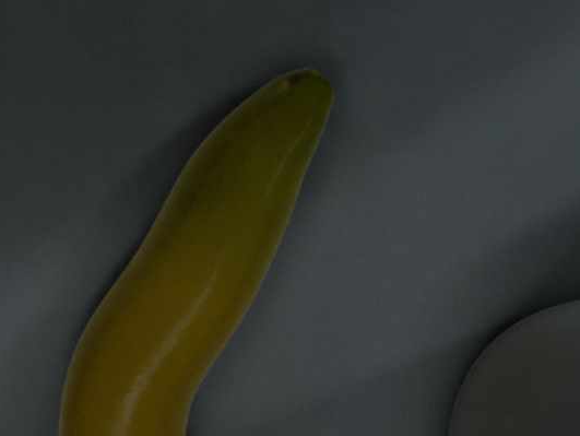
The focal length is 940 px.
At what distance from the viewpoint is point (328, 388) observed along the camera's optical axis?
289mm

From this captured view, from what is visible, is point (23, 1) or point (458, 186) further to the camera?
point (458, 186)

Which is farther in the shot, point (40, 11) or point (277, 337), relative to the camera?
point (277, 337)

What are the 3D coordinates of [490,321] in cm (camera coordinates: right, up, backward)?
(6.3, -3.3, -29.6)

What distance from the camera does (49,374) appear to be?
27.4cm

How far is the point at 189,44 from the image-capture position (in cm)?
27.1

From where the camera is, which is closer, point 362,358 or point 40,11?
point 40,11

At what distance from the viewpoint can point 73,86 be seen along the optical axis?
0.267 meters

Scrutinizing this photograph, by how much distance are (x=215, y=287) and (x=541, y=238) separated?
0.110 m

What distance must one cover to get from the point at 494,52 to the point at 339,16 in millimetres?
48

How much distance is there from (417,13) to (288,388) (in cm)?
11.8

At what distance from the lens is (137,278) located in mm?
247

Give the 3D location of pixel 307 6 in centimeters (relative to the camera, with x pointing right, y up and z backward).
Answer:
(0.5, 6.1, -27.6)

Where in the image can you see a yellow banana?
(215, 227)

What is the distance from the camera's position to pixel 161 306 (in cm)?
24.3

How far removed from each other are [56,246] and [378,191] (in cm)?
9.7

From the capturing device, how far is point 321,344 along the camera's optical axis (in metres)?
0.287

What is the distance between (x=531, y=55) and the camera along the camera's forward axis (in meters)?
0.289
